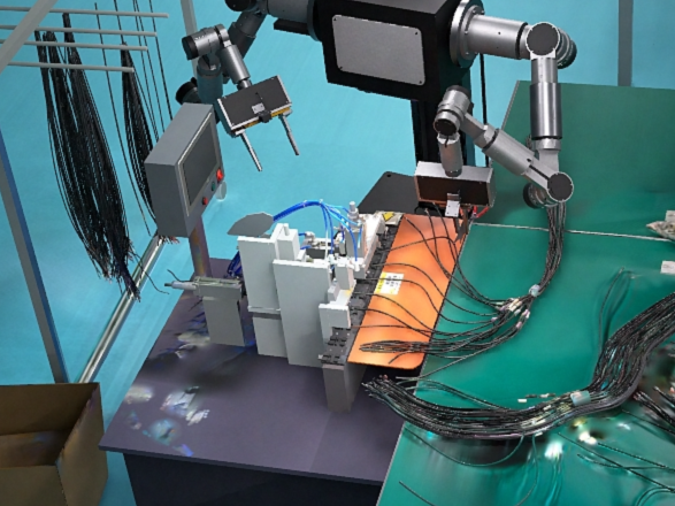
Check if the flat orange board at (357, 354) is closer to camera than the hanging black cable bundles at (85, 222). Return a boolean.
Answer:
true
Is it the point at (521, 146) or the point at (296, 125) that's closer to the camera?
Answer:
point at (521, 146)
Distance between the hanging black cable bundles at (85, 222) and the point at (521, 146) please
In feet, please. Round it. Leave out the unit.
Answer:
4
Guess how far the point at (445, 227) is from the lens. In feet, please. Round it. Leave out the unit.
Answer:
12
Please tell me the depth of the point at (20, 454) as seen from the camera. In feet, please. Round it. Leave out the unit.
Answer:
13
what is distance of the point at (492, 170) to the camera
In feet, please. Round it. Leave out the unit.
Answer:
11
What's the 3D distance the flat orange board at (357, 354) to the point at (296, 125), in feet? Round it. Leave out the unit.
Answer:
7
